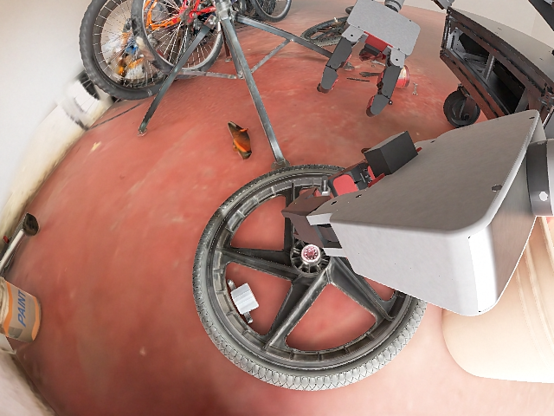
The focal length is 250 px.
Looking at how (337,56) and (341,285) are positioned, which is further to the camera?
(337,56)

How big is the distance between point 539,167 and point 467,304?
0.257 ft

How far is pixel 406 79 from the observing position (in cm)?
77.2

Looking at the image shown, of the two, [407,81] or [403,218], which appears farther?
[407,81]

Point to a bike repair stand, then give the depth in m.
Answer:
[223, 7], 0.626 m

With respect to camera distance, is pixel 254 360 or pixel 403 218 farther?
pixel 254 360

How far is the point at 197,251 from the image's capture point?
1.633 feet

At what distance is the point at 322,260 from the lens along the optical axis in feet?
1.473

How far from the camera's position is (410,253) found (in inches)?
3.76

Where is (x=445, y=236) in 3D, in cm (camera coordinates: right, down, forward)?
(6.0, 1.0, 7.2)

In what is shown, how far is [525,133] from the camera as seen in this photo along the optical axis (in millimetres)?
89

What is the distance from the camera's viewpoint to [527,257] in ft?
0.536

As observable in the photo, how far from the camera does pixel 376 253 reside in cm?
12.4

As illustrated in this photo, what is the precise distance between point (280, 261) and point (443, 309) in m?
0.357

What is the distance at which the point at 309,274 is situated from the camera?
1.426ft

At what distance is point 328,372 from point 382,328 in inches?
4.73

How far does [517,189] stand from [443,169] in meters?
0.053

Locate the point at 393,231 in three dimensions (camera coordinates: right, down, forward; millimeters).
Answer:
(52, 11, 100)
